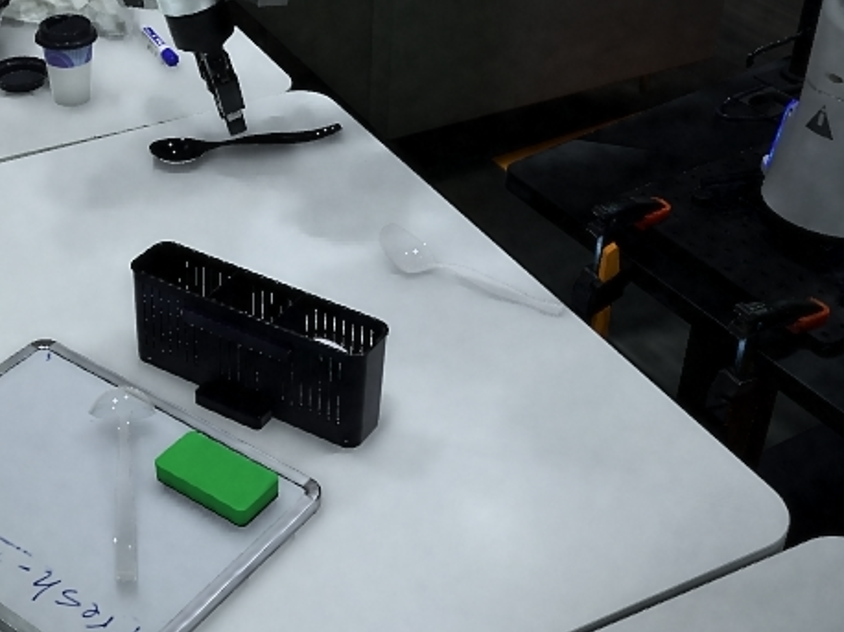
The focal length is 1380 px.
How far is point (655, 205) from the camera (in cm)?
147.6
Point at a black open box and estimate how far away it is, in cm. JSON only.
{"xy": [185, 316], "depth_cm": 130.4}
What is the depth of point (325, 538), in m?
1.19
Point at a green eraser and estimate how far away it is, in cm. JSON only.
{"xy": [246, 500], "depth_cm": 117.5}
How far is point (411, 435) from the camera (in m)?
1.29
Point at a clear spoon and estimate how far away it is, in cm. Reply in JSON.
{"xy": [411, 251], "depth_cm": 152.7}
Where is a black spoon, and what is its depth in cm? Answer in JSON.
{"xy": [183, 153], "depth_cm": 172.0}
